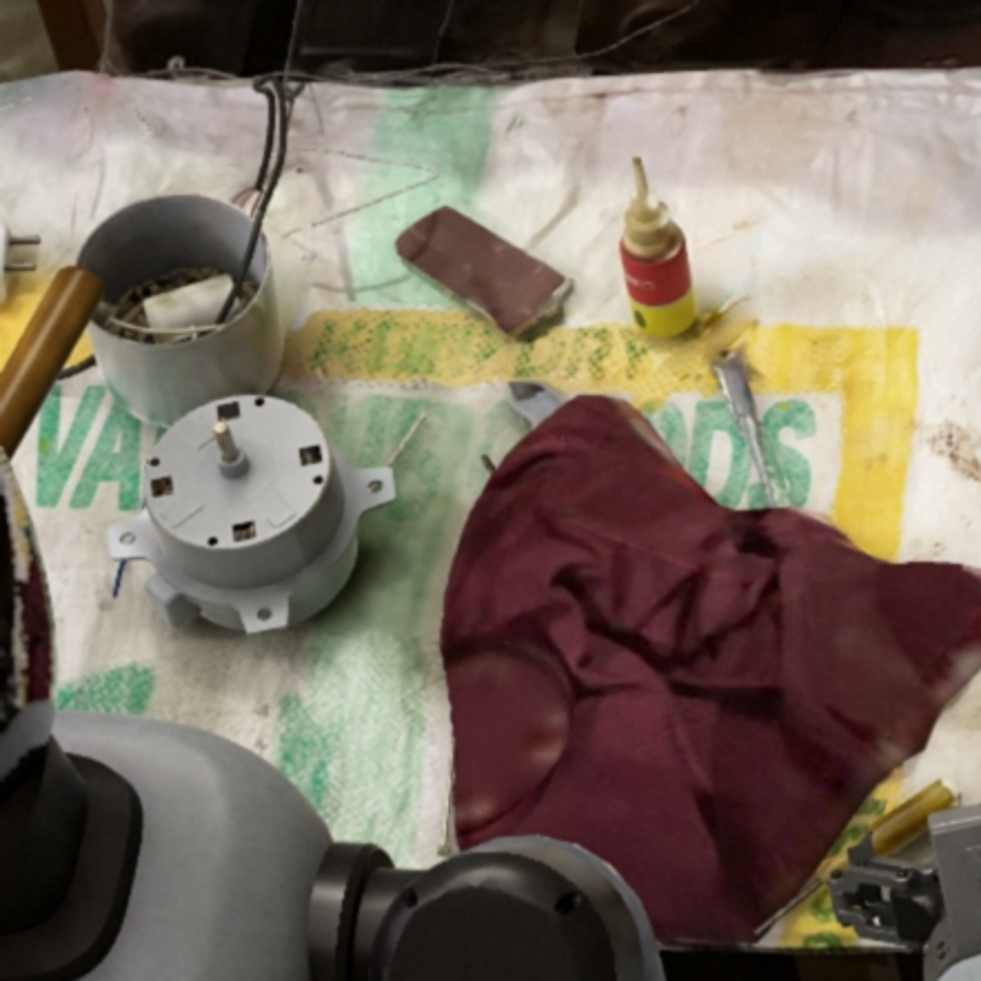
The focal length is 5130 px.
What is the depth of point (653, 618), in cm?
267.7
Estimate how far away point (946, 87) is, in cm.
289.7
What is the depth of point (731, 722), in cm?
263.6
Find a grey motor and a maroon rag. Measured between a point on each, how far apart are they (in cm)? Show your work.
Grey motor: pixel (298, 535), depth ~ 269.3 cm
Maroon rag: pixel (598, 715), depth ~ 263.3 cm
Gap in the image plane ~ 18.5 cm
Depth gap = 269.3 - 263.3 = 6.0 cm
Straight-line distance = sqrt(gap in the image plane**2 + depth gap**2) = sqrt(18.5**2 + 6.0**2) = 19.4 cm
